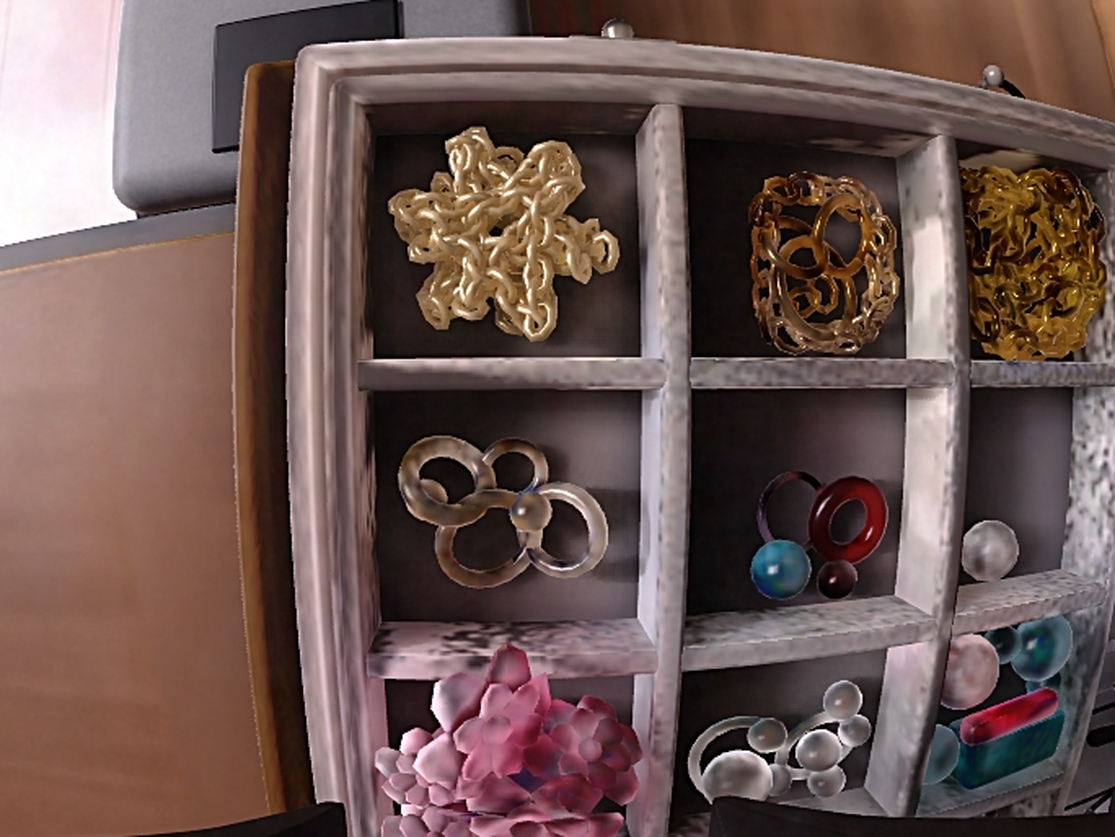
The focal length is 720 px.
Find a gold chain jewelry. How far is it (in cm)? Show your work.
Position in the image: (504, 270)
Endpoints: (452, 139), (549, 336)
Size in pixels = √((549 - 452)² + (336 - 139)²) = 220 px
Physical size ≈ 3.6 cm
Depth = focal length × physical size / size in pixels = 720 × 3.6 / 220 = 11.8 cm
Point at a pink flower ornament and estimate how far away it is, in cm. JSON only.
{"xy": [471, 803], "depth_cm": 10.1}
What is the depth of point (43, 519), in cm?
17.2
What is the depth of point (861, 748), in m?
0.126
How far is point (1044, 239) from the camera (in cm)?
11.7
